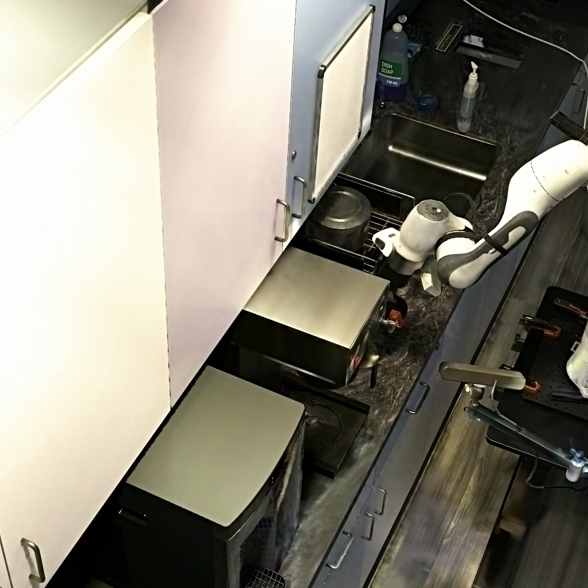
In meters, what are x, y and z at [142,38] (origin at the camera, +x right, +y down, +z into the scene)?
(-0.202, -0.341, 1.515)

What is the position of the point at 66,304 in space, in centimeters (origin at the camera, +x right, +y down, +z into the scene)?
(-31.5, 1.4, 157.3)

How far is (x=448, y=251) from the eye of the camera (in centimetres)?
253.5

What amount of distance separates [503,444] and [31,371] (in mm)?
1536

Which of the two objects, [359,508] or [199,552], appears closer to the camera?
[199,552]

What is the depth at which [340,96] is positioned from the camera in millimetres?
2407

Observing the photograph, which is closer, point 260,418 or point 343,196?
point 260,418

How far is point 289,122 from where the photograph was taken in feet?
7.155

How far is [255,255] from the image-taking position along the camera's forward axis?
2267 millimetres

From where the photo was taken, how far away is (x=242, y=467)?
2.085 m

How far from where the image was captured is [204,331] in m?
2.142

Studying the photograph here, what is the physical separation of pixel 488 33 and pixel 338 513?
2063 millimetres

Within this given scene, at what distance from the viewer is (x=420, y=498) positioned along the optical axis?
11.768 feet

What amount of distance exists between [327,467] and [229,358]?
0.349 metres

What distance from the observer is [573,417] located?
2.847 meters

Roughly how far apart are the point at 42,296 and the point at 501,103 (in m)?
2.432

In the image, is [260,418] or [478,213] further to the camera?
[478,213]

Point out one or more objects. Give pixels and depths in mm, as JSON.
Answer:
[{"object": "wall cupboard door", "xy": [318, 117], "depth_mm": 2303}]
